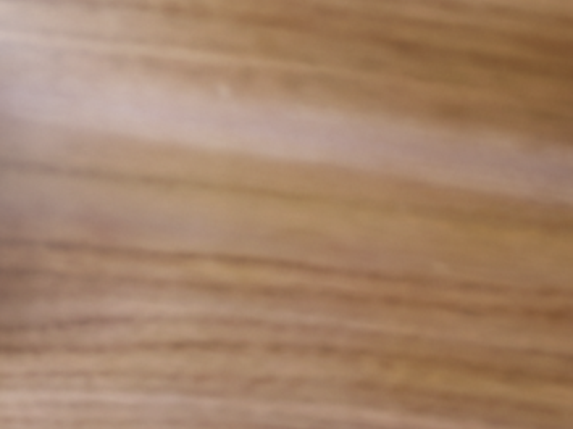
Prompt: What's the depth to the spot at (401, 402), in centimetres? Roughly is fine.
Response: around 39 centimeters

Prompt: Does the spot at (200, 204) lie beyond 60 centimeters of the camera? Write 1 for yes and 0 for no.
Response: 0

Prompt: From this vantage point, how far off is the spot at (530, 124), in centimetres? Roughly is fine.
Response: around 38 centimeters

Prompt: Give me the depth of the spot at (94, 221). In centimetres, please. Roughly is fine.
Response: around 37 centimeters

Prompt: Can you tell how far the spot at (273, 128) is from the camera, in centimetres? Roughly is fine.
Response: around 37 centimeters

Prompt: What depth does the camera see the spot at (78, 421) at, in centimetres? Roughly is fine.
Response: around 38 centimeters

